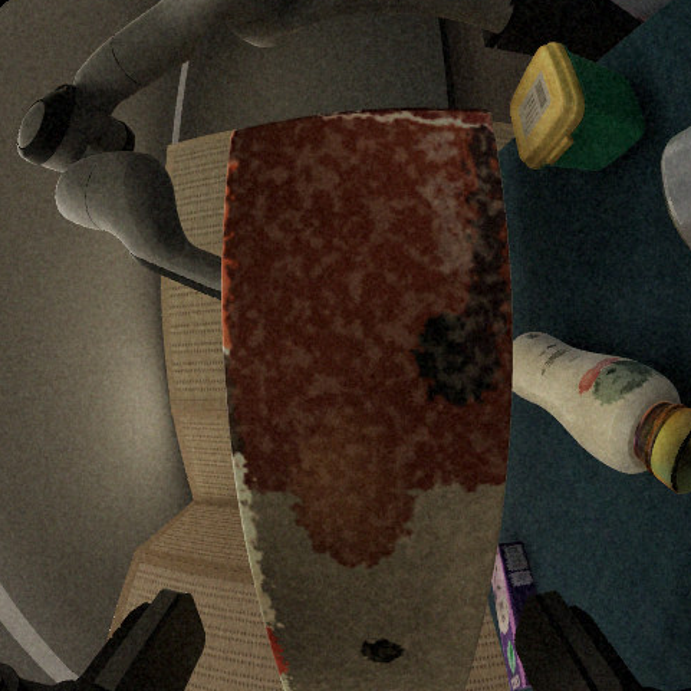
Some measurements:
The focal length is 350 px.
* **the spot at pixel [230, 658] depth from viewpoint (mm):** 638
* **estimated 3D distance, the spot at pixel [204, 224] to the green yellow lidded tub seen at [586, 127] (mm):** 1254
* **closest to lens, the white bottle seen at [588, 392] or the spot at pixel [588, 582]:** white bottle seen at [588, 392]
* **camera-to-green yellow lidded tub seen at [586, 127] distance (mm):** 154
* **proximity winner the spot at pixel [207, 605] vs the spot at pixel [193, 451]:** spot at pixel [207, 605]
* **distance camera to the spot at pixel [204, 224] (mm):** 1177
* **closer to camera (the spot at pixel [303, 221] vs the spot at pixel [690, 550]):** spot at pixel [303, 221]
